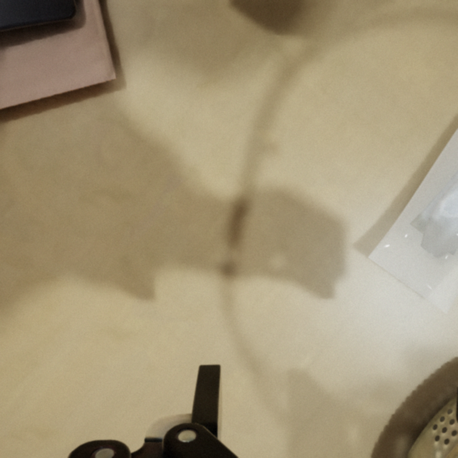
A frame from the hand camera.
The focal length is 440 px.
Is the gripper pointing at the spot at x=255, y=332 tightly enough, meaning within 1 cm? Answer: nope
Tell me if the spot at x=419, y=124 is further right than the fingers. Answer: yep
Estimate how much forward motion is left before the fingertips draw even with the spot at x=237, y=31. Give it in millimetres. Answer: About 64 mm.
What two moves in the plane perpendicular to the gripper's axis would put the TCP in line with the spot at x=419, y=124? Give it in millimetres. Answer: Move the gripper 53 mm right and 96 mm up.
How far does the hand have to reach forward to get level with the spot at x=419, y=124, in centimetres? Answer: Around 6.4 cm to go.
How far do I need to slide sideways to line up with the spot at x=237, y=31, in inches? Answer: Roughly 1.3 in left for the spot at x=237, y=31.
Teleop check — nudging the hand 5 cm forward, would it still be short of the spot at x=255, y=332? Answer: yep
